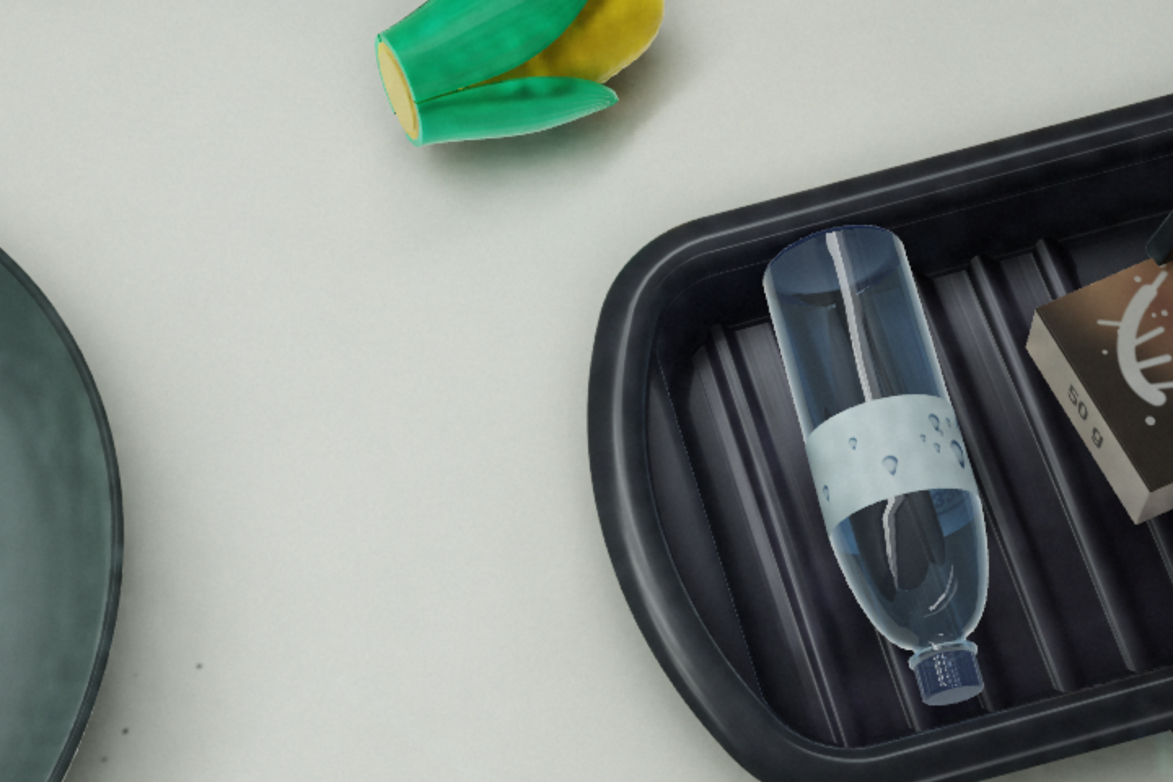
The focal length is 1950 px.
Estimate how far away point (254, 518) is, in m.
0.50
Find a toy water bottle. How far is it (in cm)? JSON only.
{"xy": [888, 559], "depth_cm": 44.0}
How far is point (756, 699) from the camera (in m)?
0.44
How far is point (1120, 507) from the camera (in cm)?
47.1
